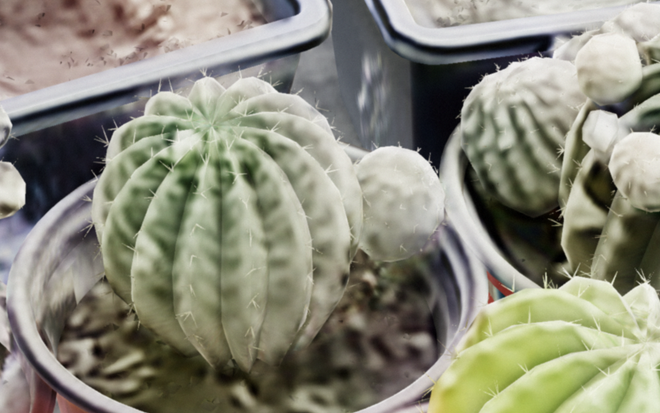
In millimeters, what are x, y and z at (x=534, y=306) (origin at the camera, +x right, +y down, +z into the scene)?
(44, 21, 466)

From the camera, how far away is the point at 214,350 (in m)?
0.54

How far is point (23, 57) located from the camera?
64.6cm

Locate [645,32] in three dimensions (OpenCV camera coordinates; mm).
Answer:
(85, -47, 589)

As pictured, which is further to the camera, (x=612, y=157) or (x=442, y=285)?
(x=442, y=285)

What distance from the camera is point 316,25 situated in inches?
23.67

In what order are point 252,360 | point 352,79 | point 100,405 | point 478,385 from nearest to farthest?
point 478,385, point 100,405, point 252,360, point 352,79

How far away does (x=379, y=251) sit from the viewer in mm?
555

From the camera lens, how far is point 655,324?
46.2 centimetres

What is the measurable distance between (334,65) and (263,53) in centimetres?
18.0

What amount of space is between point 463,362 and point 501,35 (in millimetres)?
167

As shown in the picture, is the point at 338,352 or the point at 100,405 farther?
the point at 338,352

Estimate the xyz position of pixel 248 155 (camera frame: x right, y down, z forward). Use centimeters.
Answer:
(-1.9, -1.2, 52.2)

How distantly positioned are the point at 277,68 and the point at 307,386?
10.2 cm

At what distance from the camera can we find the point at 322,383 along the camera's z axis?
55.8cm

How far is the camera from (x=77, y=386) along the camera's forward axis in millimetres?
519

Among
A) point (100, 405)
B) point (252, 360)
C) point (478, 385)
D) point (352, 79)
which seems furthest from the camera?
point (352, 79)

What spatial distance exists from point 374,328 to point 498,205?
0.05 m

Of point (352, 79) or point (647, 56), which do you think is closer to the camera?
point (647, 56)

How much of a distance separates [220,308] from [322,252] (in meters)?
0.03

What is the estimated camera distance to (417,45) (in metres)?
0.60

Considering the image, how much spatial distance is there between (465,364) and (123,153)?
11.6cm

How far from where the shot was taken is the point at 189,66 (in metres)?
0.59
